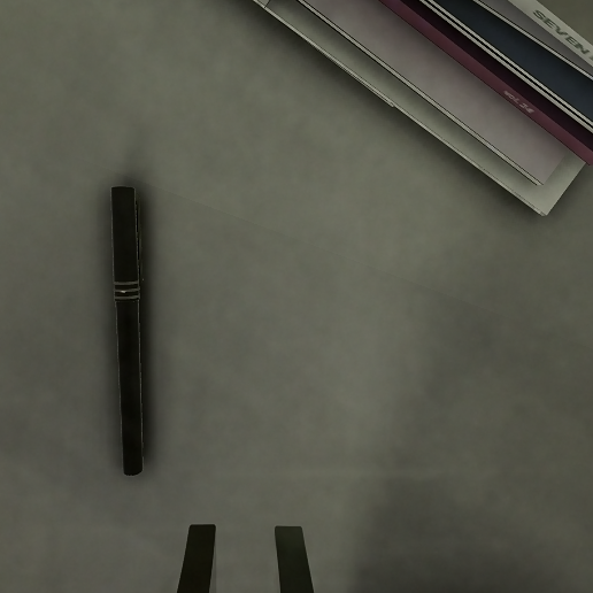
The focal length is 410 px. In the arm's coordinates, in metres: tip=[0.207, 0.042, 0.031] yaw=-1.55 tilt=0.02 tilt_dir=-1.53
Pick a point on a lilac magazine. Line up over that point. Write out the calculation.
Lilac magazine: pixel (357, 14)
Where the gripper would land: (244, 412)
Gap right in the picture ≈ 0.047 m
Gap up in the picture ≈ 0.176 m
Picture right, in the arm's axes = (cos(yaw), sin(yaw)) = (cos(-1.55), sin(-1.55)) = (0.021, -1.000)
Picture up, in the arm's axes = (-sin(yaw), cos(yaw)) = (1.000, 0.021)
Move = gap right × picture right + gap up × picture up = 0.047 × (0.021, -1.000) + 0.176 × (1.000, 0.021) = (0.177, -0.043) m
Goal = tip + move = (0.207, 0.042) + (0.177, -0.043) = (0.384, -0.001) m
Length of the move = √(0.177² + (-0.043)²) = 0.182 m
Already lined up (within 0.02 m)? 0.182 ≥ 0.02, so no
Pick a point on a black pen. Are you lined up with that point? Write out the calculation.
Black pen: pixel (124, 309)
Where the gripper would land: (244, 412)
Gap right in the picture ≈ -0.054 m
Gap up in the picture ≈ 0.054 m
Picture right, in the arm's axes = (cos(yaw), sin(yaw)) = (cos(-1.55), sin(-1.55)) = (0.021, -1.000)
Picture up, in the arm's axes = (-sin(yaw), cos(yaw)) = (1.000, 0.021)
Move = gap right × picture right + gap up × picture up = -0.054 × (0.021, -1.000) + 0.054 × (1.000, 0.021) = (0.053, 0.055) m
Goal = tip + move = (0.207, 0.042) + (0.053, 0.055) = (0.260, 0.097) m
Length of the move = √(0.053² + 0.055²) = 0.076 m
Lined up (within 0.02 m)? 0.076 ≥ 0.02, so no
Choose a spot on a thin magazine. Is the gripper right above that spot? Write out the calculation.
Thin magazine: pixel (501, 8)
Where the gripper would land: (244, 412)
Gap right in the picture ≈ 0.096 m
Gap up in the picture ≈ 0.171 m
Picture right, in the arm's axes = (cos(yaw), sin(yaw)) = (cos(-1.55), sin(-1.55)) = (0.021, -1.000)
Picture up, in the arm's axes = (-sin(yaw), cos(yaw)) = (1.000, 0.021)
Move = gap right × picture right + gap up × picture up = 0.096 × (0.021, -1.000) + 0.171 × (1.000, 0.021) = (0.173, -0.092) m
Goal = tip + move = (0.207, 0.042) + (0.173, -0.092) = (0.380, -0.050) m
Length of the move = √(0.173² + (-0.092)²) = 0.196 m
Lined up (within 0.02 m)? 0.196 ≥ 0.02, so no
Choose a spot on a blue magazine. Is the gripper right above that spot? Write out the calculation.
Blue magazine: pixel (469, 16)
Where the gripper would land: (244, 412)
Gap right in the picture ≈ 0.085 m
Gap up in the picture ≈ 0.169 m
Picture right, in the arm's axes = (cos(yaw), sin(yaw)) = (cos(-1.55), sin(-1.55)) = (0.021, -1.000)
Picture up, in the arm's axes = (-sin(yaw), cos(yaw)) = (1.000, 0.021)
Move = gap right × picture right + gap up × picture up = 0.085 × (0.021, -1.000) + 0.169 × (1.000, 0.021) = (0.171, -0.081) m
Goal = tip + move = (0.207, 0.042) + (0.171, -0.081) = (0.378, -0.039) m
Length of the move = √(0.171² + (-0.081)²) = 0.189 m
Lined up (within 0.02 m)? 0.189 ≥ 0.02, so no
